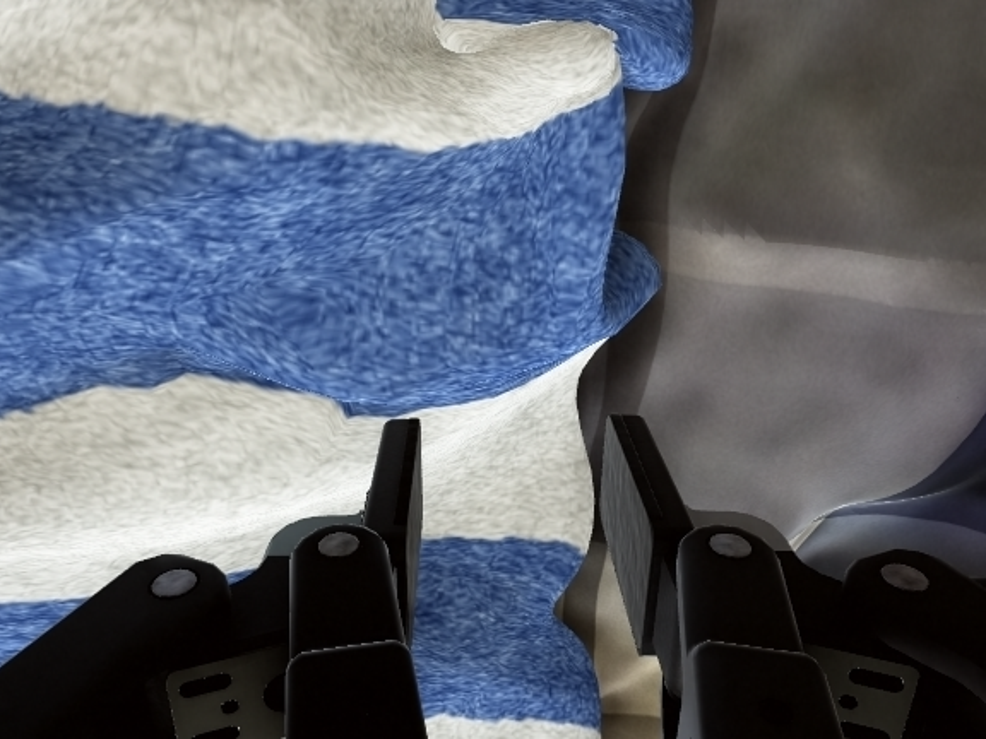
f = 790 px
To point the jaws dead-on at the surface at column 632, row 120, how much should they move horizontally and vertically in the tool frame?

2.4 cm to the right, 5.6 cm up

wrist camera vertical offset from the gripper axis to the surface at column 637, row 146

5.0 cm up

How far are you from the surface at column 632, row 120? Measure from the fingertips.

Around 7.1 cm

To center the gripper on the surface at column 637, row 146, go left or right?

Right

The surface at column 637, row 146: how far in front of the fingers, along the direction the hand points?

Around 4.0 cm

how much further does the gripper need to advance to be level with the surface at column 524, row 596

Around 2.4 cm

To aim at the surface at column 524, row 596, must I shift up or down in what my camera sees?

Down

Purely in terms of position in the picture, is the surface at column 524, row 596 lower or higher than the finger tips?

Lower

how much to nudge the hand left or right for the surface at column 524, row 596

0.5 cm to the right

